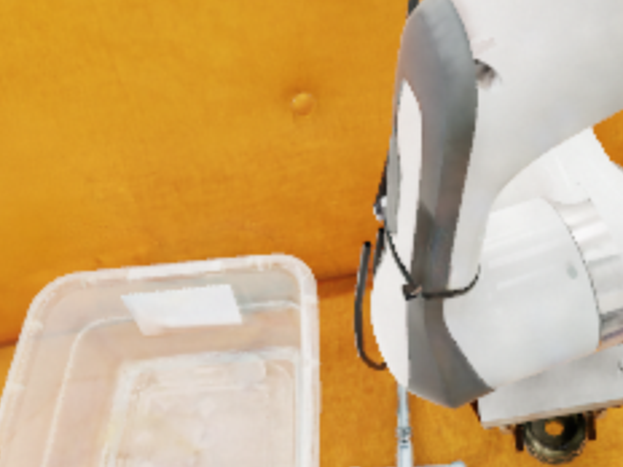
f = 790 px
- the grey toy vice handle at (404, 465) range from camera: 74.4cm.
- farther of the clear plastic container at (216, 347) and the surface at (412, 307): The clear plastic container at (216, 347).
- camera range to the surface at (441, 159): 30.0cm.
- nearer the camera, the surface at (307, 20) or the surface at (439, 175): The surface at (439, 175).
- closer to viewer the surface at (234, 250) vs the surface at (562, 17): The surface at (562, 17).
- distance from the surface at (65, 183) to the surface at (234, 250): 18.1cm.
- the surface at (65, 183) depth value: 81.9cm.
